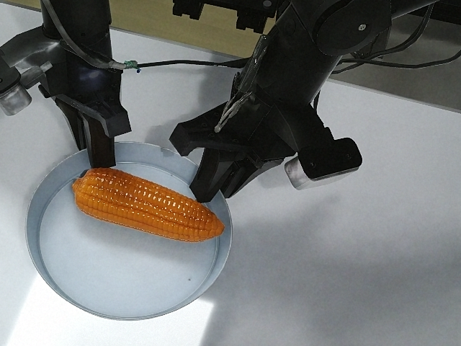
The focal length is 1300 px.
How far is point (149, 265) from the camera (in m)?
1.125
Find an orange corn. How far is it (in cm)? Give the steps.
Location: (165, 211)
Endpoints: (72, 185), (224, 226)
Apparent span = √((224 - 72)² + (226 - 185)²) = 157 px
Actual span ≈ 13.7 cm
Depth = focal length · actual span / apparent span = 1300 · 13.7 / 157 = 113.4 cm
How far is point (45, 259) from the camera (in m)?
1.118
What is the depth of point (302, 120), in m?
1.060
